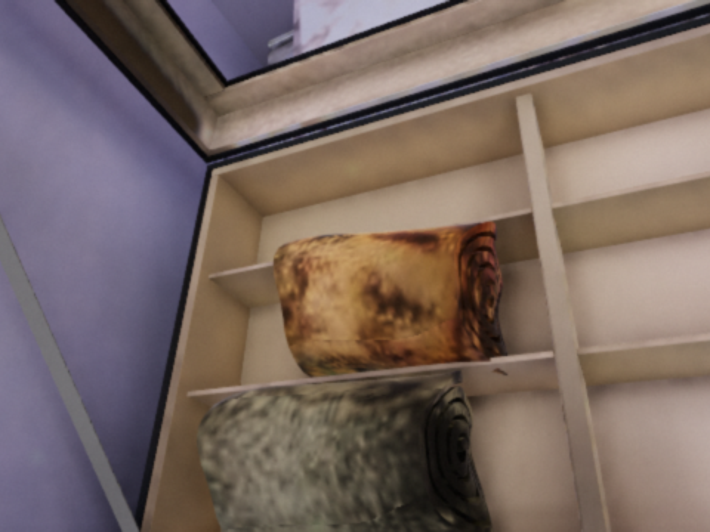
(1) depth from camera for the rolled golden-orange patterned tie located at x=382, y=274
In m, please.
Solution: Around 0.190 meters
(2) camera to the point at x=621, y=43 distance pls
In m, please.
Solution: Around 0.222 meters
(3) How far does the point at x=0, y=429 lie from the point of view of this shot? In m, please.
Solution: Around 0.195 meters
(4) Give me the difference in range between the point at x=18, y=37 and the point at x=342, y=393, the first being farther. In m, please.
Solution: Around 0.065 meters
(5) Estimate depth: the point at x=346, y=390. In m, please.
Solution: Around 0.191 meters
(6) Find the depth of the point at x=550, y=522. In m, please.
Solution: Around 0.193 meters
(7) Where along the depth axis is the point at x=589, y=325, counting from the camera? In m, please.
Solution: Around 0.219 meters
